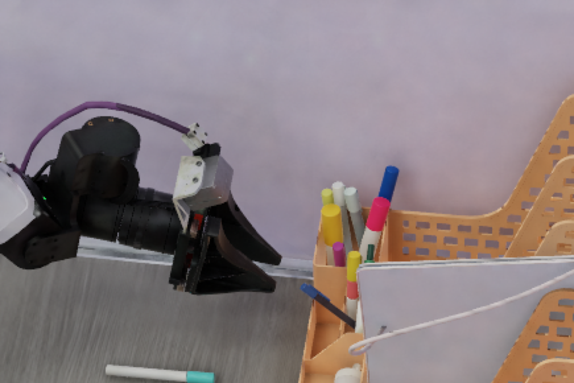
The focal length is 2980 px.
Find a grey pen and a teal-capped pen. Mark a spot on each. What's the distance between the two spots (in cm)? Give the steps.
Grey pen: at (360, 229), depth ≈ 294.2 cm
Teal-capped pen: at (122, 370), depth ≈ 290.5 cm
Offset in the image plane ≈ 27.0 cm
Depth offset = 294.2 - 290.5 = 3.7 cm
Straight-line distance = sqrt(offset in the image plane^2 + depth offset^2) = sqrt(27.0^2 + 3.7^2) = 27.3 cm
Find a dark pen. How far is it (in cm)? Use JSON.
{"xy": [308, 288], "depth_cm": 285.0}
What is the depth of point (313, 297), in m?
2.856
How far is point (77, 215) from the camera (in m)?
2.796
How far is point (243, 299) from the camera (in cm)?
297.6
